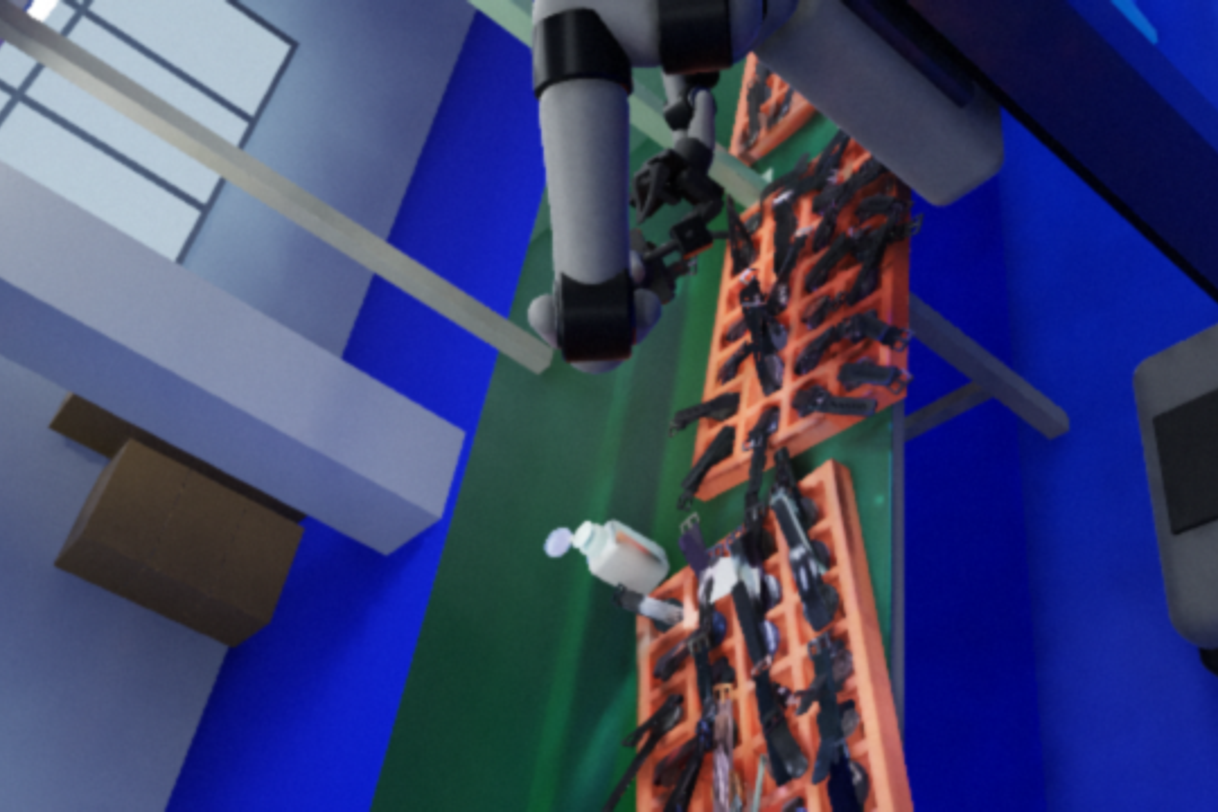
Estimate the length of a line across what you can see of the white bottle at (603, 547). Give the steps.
Physical span ≈ 14.7 cm
Edge pixels: (560, 527), (664, 576)
Apparent span = √((664 - 560)² + (576 - 527)²) = 115 px
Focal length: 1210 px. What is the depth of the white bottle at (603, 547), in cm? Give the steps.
Depth = focal length × physical span / apparent span = 1210 × 14.7 / 115 = 154.7 cm
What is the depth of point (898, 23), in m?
1.15
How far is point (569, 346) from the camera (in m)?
1.05
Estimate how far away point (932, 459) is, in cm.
237.6
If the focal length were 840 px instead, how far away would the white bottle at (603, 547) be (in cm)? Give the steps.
Depth = focal length × physical span / apparent span = 840 × 14.7 / 115 = 107.4 cm
